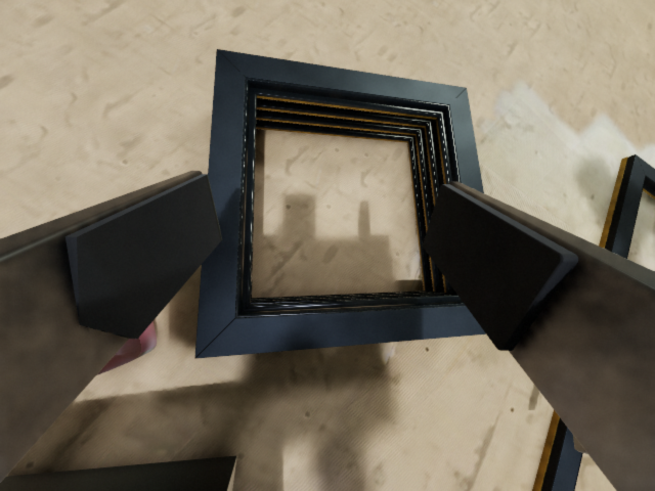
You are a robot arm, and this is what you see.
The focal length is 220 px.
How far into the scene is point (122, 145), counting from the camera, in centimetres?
Depth: 18.4 centimetres.
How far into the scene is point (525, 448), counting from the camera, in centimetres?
Depth: 20.0 centimetres.
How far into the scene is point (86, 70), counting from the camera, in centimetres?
Depth: 19.0 centimetres.
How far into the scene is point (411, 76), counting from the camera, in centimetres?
Depth: 25.6 centimetres.
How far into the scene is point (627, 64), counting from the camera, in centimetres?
Depth: 33.9 centimetres.
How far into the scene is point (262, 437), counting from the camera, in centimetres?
Depth: 16.5 centimetres.
